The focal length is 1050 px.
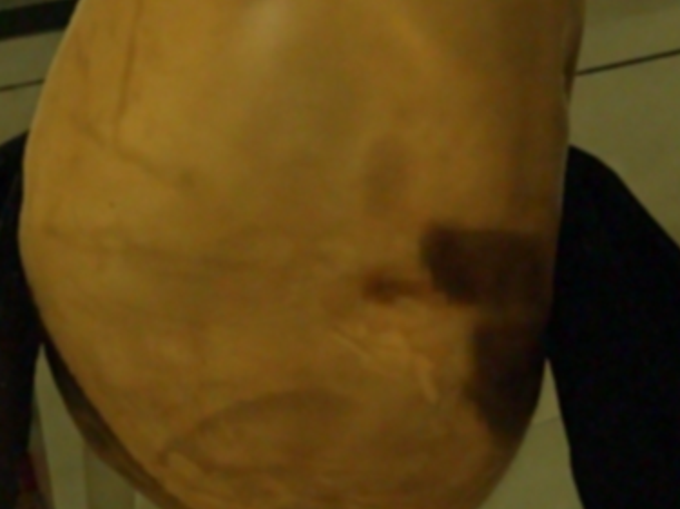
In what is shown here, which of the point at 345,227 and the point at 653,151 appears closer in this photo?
the point at 345,227

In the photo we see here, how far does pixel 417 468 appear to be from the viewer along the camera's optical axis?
0.320ft

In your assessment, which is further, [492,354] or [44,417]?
[44,417]

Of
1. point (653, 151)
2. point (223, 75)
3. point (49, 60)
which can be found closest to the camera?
point (223, 75)

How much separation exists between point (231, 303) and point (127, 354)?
11 mm

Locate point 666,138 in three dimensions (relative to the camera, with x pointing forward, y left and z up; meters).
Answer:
(0.450, -0.137, 0.049)

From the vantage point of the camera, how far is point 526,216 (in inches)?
3.49

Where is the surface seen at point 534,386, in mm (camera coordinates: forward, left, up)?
(101, -18, -12)

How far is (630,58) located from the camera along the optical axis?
1.254 feet

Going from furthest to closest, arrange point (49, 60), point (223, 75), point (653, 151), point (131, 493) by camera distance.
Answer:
point (131, 493)
point (653, 151)
point (49, 60)
point (223, 75)

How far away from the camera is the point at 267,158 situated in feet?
0.256

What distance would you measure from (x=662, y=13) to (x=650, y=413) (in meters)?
0.305

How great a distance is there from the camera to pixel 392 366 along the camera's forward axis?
0.292ft

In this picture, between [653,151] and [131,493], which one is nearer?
[653,151]

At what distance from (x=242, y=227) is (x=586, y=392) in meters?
0.040

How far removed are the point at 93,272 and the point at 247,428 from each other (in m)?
0.019

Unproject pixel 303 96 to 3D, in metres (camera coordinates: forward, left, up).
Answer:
(0.077, 0.003, 0.012)

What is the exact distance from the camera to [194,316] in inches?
3.34

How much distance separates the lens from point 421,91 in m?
0.078

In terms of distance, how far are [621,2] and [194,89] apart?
29.6 centimetres

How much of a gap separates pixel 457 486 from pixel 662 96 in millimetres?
342

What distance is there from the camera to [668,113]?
0.430 metres

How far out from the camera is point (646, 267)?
10.9 centimetres
